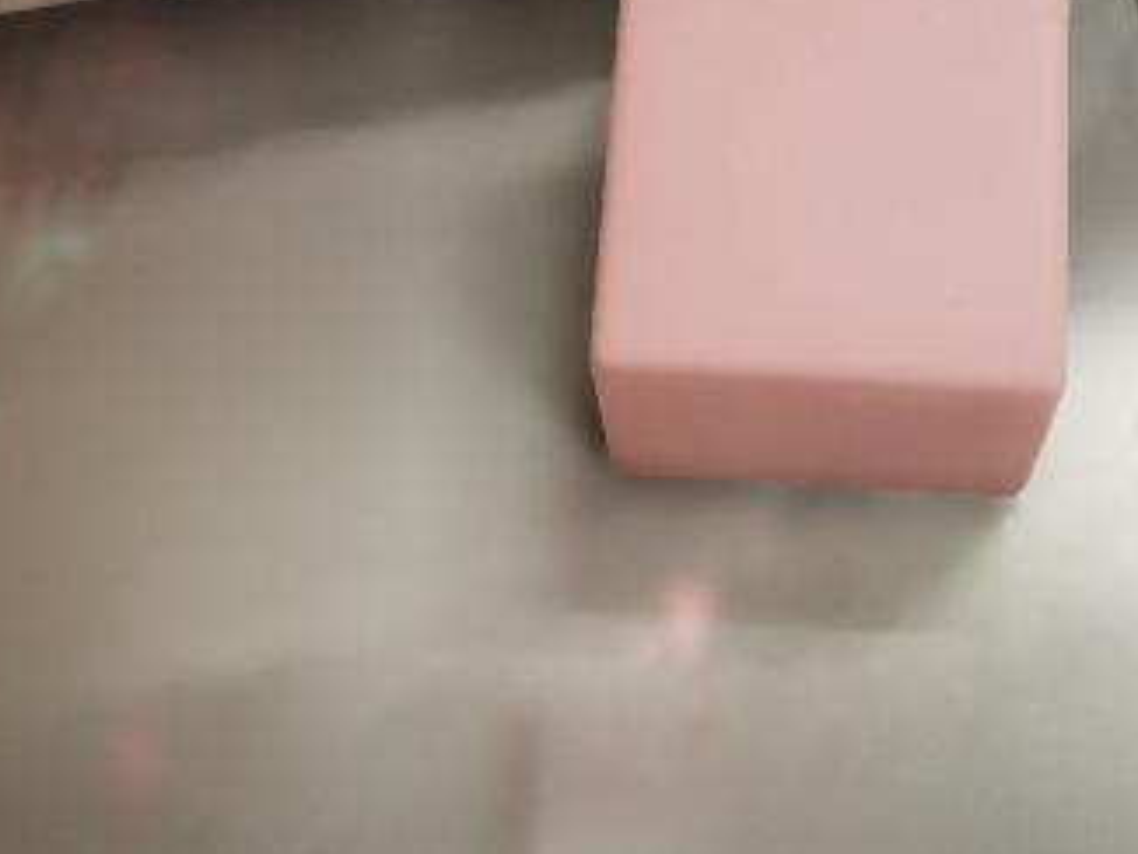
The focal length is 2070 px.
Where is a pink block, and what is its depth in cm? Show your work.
Location: (796, 176)
Edge pixels: (606, 185), (1067, 210)
Size in pixels = sqrt((1067 - 606)^2 + (210 - 185)^2) = 462 px
True size ≈ 8.8 cm
Depth = focal length * true size / size in pixels = 2070 * 8.8 / 462 = 39.4 cm
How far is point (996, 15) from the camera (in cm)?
40.9
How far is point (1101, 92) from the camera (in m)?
0.479
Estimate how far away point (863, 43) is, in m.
0.407
